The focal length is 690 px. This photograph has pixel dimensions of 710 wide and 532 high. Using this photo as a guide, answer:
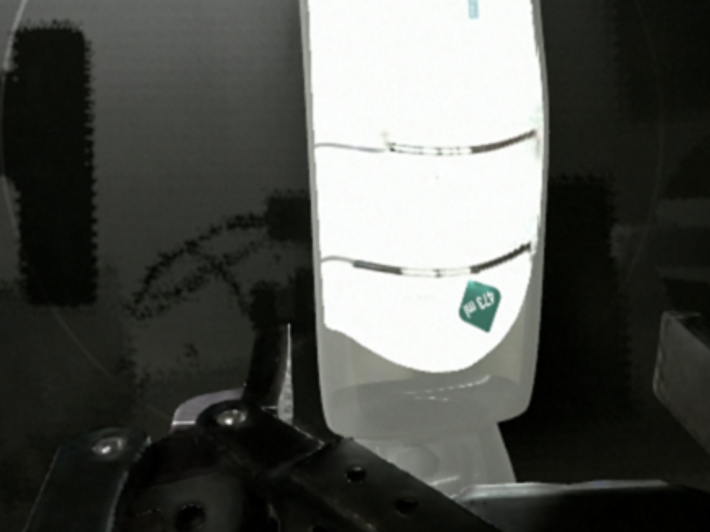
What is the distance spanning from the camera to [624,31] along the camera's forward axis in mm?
243

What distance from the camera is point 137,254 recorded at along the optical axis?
24.2 centimetres

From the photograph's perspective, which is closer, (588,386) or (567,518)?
(567,518)

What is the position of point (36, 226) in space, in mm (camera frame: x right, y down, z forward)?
(-111, -14, 240)

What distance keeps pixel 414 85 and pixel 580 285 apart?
104 millimetres

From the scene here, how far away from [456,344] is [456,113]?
0.064 metres

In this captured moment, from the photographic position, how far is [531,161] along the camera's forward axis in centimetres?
19.6

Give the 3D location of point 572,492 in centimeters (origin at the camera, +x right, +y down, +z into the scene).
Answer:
(3.1, 3.2, 9.8)

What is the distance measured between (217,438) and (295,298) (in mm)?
138

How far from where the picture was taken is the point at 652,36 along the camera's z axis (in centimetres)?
24.4

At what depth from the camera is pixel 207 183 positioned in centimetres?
24.1

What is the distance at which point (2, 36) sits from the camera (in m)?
0.235

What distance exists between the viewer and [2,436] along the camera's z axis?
24.4 centimetres

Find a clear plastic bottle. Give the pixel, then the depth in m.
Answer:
(442, 21), 0.189 m

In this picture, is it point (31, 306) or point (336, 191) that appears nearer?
point (336, 191)

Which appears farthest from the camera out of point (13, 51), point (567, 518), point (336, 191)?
point (13, 51)

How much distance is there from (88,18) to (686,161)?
0.704 ft

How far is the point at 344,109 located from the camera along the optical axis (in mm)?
188
